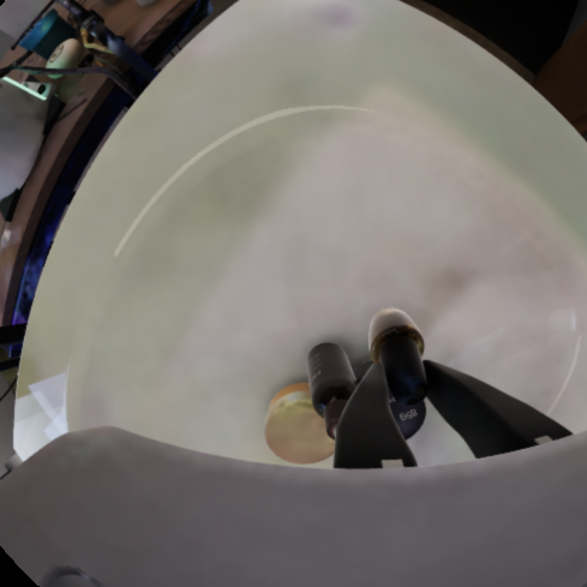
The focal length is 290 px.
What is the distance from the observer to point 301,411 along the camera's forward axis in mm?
233

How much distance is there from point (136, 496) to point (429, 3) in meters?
1.854

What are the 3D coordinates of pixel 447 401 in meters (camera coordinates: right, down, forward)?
(0.065, 0.048, 0.108)

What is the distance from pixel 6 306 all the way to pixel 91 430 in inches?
16.60

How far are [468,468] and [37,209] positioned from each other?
0.429m

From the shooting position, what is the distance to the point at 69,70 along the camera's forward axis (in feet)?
0.583

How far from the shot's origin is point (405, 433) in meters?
0.222

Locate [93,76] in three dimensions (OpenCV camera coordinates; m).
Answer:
(-0.248, -0.247, 0.217)

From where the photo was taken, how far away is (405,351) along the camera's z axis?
136 mm

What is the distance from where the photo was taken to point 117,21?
208 millimetres

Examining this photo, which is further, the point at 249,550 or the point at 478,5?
the point at 478,5

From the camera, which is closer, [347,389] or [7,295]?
[347,389]

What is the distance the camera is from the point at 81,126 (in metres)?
0.234

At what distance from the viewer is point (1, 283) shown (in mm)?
266

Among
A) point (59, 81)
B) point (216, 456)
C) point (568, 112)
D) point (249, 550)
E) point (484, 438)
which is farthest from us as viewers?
point (568, 112)

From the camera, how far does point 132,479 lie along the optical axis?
4.1 centimetres

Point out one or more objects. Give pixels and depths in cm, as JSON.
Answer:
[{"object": "brown dropper bottle", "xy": [329, 359], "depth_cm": 22.9}, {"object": "small clear bottle", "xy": [389, 324], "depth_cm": 15.4}]

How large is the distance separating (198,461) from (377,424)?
0.052 meters
